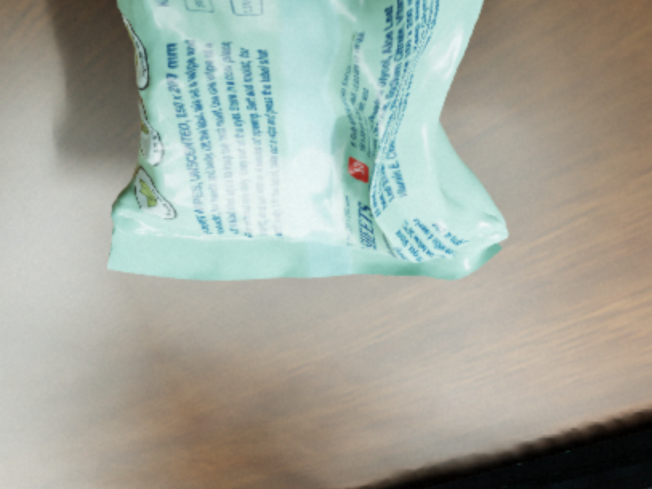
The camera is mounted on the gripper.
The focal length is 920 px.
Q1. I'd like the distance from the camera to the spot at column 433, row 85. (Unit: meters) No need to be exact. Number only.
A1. 0.14

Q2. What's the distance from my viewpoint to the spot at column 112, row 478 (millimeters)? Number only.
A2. 362

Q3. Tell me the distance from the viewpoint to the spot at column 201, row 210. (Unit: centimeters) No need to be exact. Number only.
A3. 17

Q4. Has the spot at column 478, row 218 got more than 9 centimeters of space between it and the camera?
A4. Yep

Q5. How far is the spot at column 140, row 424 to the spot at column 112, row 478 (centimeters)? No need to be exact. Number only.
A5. 6

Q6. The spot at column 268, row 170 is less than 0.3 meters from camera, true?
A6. Yep

